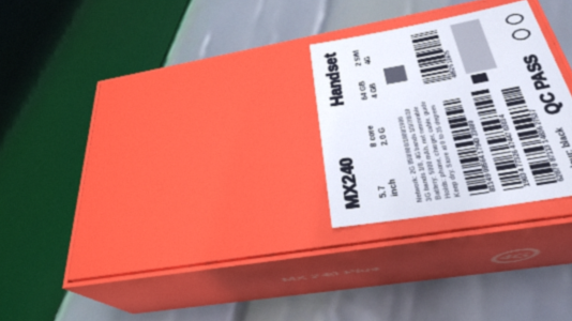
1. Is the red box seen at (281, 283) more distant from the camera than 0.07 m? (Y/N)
Y
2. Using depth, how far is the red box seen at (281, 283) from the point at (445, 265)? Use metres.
Around 0.058 m
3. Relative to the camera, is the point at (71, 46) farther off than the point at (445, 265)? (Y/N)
Y
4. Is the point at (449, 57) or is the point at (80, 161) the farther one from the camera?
The point at (80, 161)
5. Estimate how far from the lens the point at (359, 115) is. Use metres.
Around 0.157 m
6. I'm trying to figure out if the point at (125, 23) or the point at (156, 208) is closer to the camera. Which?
The point at (156, 208)
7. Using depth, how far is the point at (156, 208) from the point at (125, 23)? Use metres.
Around 0.194 m
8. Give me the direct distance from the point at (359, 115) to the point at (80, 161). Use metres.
Around 0.174 m
